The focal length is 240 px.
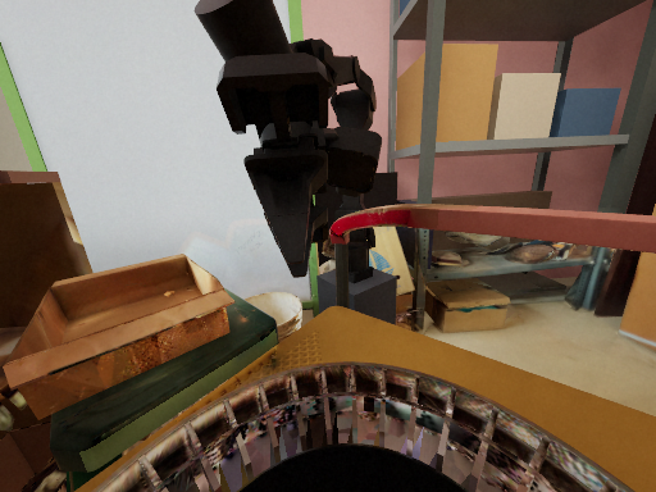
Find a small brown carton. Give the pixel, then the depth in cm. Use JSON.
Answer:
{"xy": [473, 301], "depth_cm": 103.4}

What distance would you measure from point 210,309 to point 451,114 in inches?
38.91

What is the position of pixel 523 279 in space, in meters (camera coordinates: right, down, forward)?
(1.137, 0.198, 1.385)

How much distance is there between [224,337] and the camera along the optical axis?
0.38 meters

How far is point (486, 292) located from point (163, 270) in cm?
124.0

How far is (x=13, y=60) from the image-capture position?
69.8 centimetres

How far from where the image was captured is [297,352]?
1.067 feet

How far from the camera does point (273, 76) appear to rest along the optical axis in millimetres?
127

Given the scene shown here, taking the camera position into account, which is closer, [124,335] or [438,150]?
[124,335]

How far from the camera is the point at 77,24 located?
0.69 m

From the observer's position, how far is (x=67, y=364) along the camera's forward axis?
0.829 feet

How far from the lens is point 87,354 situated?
26.4cm

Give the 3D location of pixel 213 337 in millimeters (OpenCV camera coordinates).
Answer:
(-180, 144, 374)

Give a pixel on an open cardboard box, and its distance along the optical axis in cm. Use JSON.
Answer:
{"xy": [63, 351], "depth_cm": 25.9}

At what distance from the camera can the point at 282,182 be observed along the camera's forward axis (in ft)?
0.59

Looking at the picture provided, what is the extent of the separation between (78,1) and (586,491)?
4.098 feet

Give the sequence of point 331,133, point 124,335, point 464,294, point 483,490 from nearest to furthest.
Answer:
point 483,490
point 331,133
point 124,335
point 464,294

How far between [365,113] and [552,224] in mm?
375

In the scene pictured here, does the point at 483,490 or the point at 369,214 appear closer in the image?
the point at 483,490
